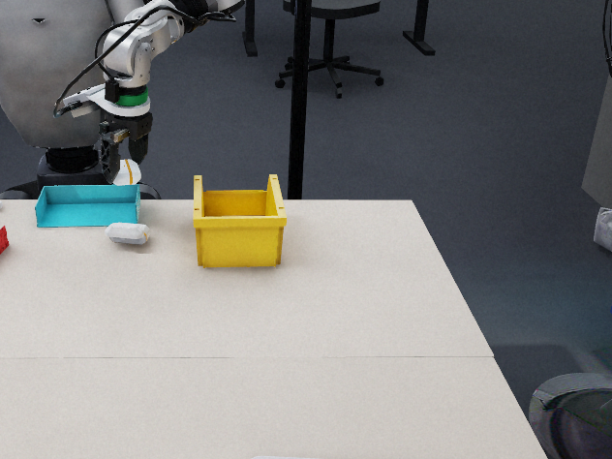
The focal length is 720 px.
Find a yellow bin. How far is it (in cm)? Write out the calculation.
Pixel: (230, 217)
Endpoints: (193, 221), (286, 220)
Size in the image = sqrt((286 - 193)**2 + (221 - 220)**2) = 93 px
True size ~ 11.9 cm
Depth = focal length * true size / size in the image = 720 * 11.9 / 93 = 92.1 cm
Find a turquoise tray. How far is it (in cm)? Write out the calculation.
Pixel: (118, 202)
Endpoints: (34, 207), (140, 204)
Size in the image = sqrt((140 - 34)**2 + (207 - 204)**2) = 106 px
True size ~ 15.4 cm
Depth = focal length * true size / size in the image = 720 * 15.4 / 106 = 104.6 cm
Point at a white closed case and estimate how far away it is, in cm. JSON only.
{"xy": [129, 168], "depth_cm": 101.8}
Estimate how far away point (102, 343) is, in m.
0.815
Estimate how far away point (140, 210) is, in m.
1.113
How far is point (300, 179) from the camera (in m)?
2.184
